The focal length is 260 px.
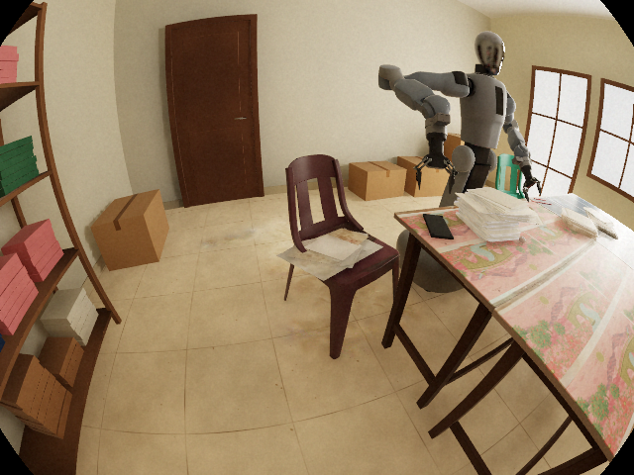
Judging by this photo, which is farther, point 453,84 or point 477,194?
point 453,84

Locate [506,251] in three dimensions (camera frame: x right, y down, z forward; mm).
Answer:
(617, 47, 670)

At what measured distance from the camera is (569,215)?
845mm

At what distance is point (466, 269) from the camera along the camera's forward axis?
1.976 feet

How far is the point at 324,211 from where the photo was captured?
4.250ft

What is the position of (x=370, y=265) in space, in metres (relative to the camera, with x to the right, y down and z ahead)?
(0.230, 0.120, 1.067)

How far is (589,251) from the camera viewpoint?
64.6 cm

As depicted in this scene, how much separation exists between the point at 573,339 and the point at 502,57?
1.235 metres

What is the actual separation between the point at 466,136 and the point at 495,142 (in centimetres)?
16.7

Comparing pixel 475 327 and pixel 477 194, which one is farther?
pixel 477 194

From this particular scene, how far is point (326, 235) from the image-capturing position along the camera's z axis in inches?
49.18

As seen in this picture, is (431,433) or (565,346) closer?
(565,346)

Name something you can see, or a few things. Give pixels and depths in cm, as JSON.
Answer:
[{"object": "maroon plastic chair", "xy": [342, 286], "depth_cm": 96.4}, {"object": "papers", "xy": [318, 257], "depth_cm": 108.7}, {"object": "black rectangular slab", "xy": [435, 231], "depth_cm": 76.3}]

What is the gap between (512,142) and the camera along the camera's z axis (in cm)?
114.1

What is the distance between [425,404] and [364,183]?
7.477ft

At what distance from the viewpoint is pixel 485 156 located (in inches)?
42.90

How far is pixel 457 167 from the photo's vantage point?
45.57 inches

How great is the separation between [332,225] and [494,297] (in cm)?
91.9
